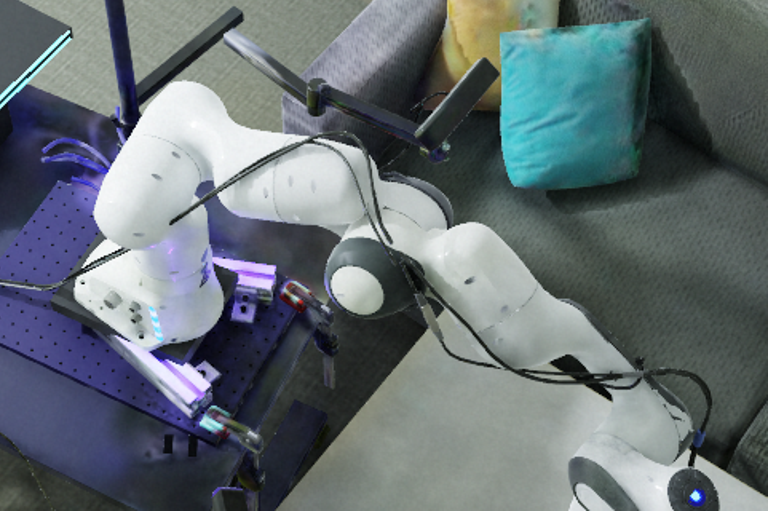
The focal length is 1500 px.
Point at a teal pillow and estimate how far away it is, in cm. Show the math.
Position in the image: (585, 98)
Endpoints: (575, 25), (578, 186)
Span in pixels = sqrt((578 - 575)**2 + (186 - 25)**2) = 161 px
True span ~ 29.4 cm
Depth = focal length * true span / span in pixels = 1500 * 29.4 / 161 = 273.9 cm
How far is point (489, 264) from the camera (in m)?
1.764
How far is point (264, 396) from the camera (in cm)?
221.5
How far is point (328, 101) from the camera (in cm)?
238.9
